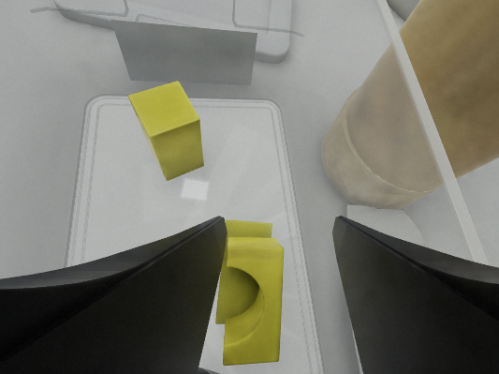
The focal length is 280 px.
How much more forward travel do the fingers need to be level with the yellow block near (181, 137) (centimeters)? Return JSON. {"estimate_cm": 6.0}
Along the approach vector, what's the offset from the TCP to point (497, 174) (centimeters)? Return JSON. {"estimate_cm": 13.0}
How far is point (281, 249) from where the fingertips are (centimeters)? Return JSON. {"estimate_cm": 3.2}
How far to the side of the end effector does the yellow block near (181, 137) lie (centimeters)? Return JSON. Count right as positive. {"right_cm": -5.6}
